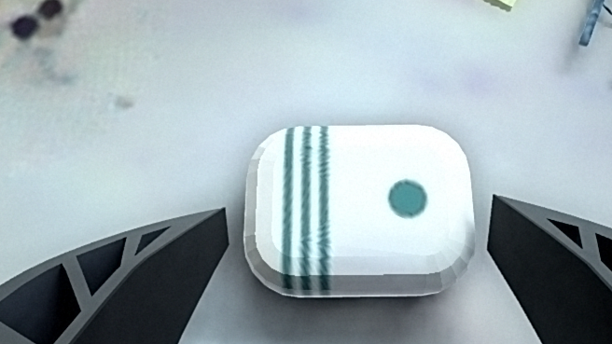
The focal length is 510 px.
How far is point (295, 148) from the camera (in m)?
0.132
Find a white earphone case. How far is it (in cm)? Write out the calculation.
Position in the image: (377, 211)
Edges: (244, 212), (472, 209)
Span in pixels = √((472 − 244)² + (212 − 209)²) = 228 px
True span ≈ 5.8 cm
Depth = focal length × true span ÷ span in pixels = 510 × 5.8 ÷ 228 = 13.0 cm
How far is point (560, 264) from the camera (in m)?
0.094
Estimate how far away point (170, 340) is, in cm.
10.0
